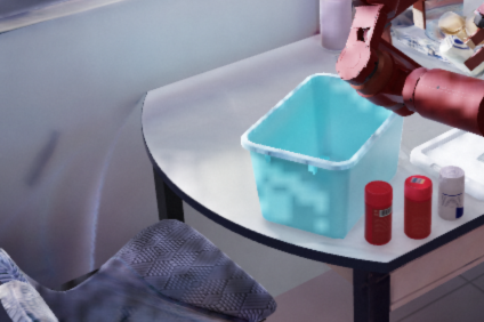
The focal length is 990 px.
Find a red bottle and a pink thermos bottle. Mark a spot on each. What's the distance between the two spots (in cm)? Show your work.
Red bottle: at (418, 228), depth ≈ 170.5 cm
Pink thermos bottle: at (339, 11), depth ≈ 237.5 cm
Offset in the image plane ≈ 44.6 cm
Depth offset = 237.5 - 170.5 = 67.0 cm
Straight-line distance = √(offset in the image plane² + depth offset²) = √(44.6² + 67.0²) = 80.5 cm
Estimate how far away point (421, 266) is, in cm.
176.7
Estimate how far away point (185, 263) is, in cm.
216.3
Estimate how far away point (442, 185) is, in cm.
173.7
